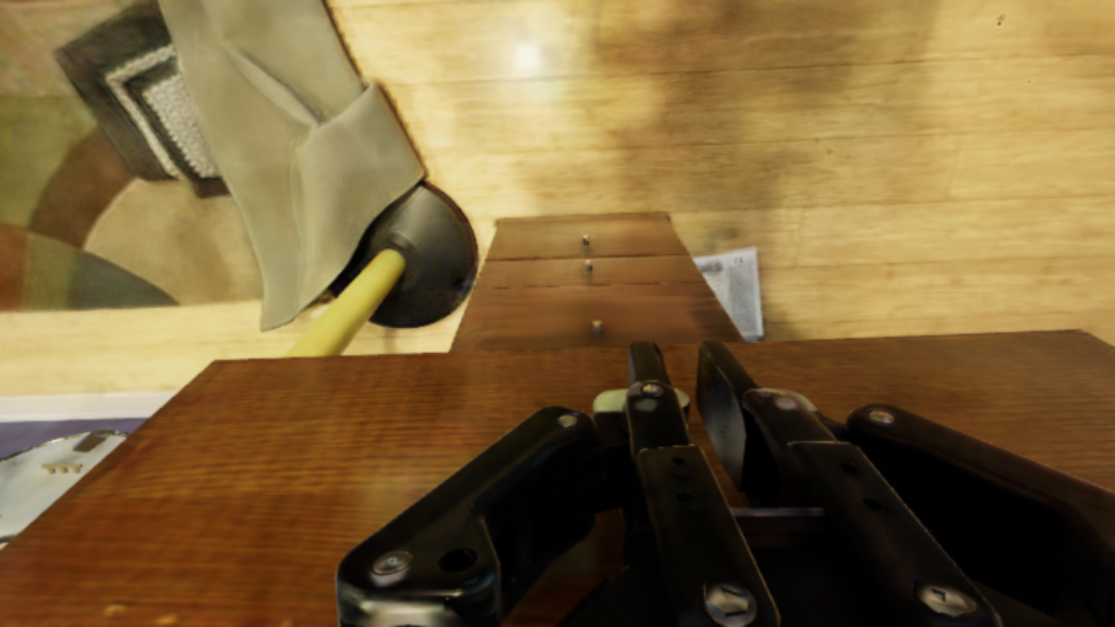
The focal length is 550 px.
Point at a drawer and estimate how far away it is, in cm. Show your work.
Position in the image: (635, 228)
Edges: (492, 239), (677, 234)
Apparent size = √((677 - 492)² + (239 - 234)²) = 185 px
True size ≈ 35.1 cm
Depth = focal length · true size / apparent size = 550 · 35.1 / 185 = 104.4 cm
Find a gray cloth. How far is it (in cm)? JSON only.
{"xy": [311, 183], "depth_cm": 99.8}
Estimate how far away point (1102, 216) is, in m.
1.184
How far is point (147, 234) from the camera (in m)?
1.205
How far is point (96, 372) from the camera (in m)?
1.361
